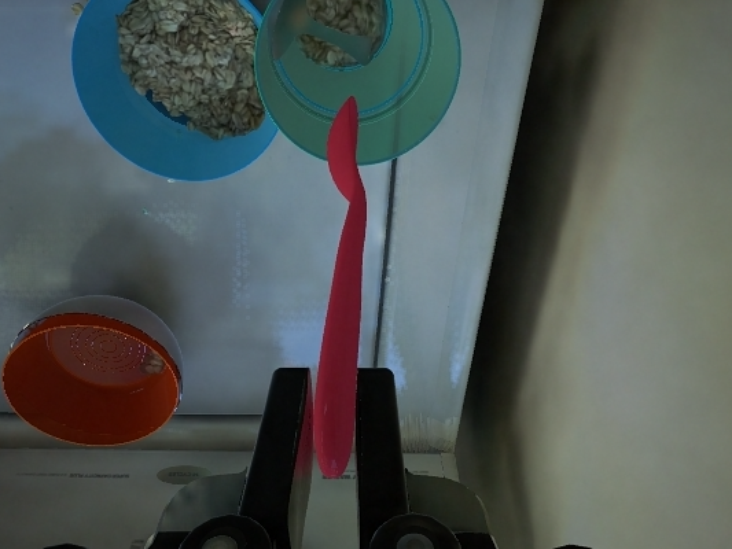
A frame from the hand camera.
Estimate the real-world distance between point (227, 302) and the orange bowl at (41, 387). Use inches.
6.0 inches
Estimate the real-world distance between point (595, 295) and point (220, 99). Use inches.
11.4 inches
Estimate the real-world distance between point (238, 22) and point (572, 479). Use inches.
15.6 inches
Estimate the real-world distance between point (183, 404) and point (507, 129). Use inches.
14.4 inches
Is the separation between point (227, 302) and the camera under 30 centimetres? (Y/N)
N
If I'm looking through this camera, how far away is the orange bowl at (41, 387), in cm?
44.2 centimetres
